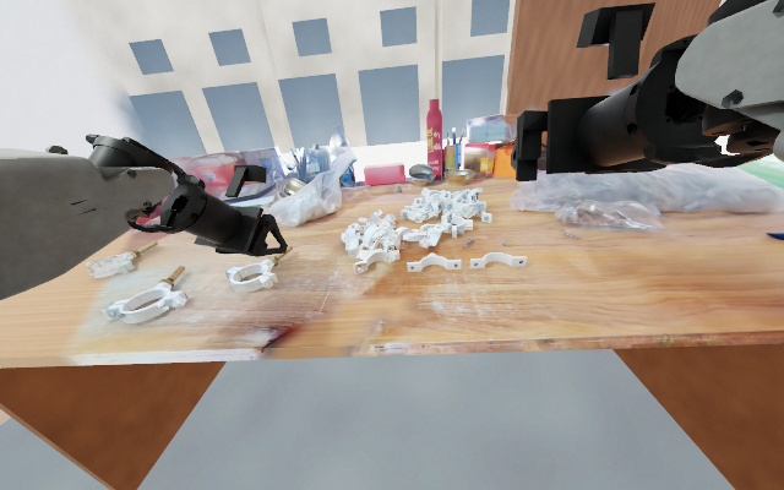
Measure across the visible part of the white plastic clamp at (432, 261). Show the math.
True size ≈ 8.5 cm
Endpoints: (406, 263), (460, 260)
Size in the image = √((460 - 406)² + (263 - 260)²) = 54 px
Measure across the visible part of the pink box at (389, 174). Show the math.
True size ≈ 14.4 cm
Endpoints: (363, 177), (405, 173)
Size in the image = √((405 - 363)² + (177 - 173)²) = 42 px
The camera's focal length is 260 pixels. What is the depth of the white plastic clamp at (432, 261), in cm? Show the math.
Distance from the camera = focal length × true size / size in the image = 260 × 8.5 / 54 = 40.9 cm
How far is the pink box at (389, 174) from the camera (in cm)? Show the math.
Distance from the camera = focal length × true size / size in the image = 260 × 14.4 / 42 = 89.1 cm
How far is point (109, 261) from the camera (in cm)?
52.2
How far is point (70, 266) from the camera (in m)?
0.203
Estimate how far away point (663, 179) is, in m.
0.497
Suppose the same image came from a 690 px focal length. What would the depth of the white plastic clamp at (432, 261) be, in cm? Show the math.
Distance from the camera = focal length × true size / size in the image = 690 × 8.5 / 54 = 108.6 cm
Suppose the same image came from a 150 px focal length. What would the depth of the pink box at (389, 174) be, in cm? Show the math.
Distance from the camera = focal length × true size / size in the image = 150 × 14.4 / 42 = 51.4 cm
